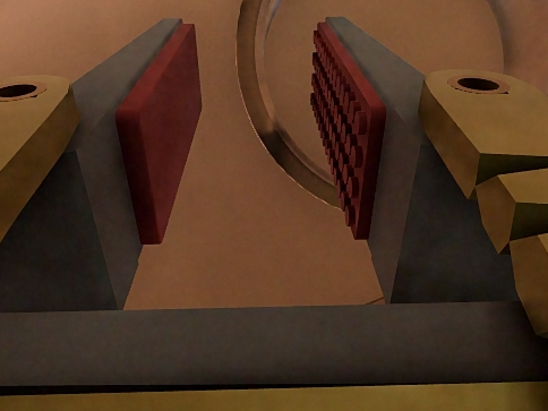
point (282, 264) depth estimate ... 13.6 cm
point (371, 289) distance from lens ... 13.7 cm
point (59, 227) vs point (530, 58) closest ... point (59, 227)
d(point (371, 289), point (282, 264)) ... 2.9 cm
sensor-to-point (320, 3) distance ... 12.5 cm
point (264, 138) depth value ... 10.6 cm
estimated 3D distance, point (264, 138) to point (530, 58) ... 7.6 cm
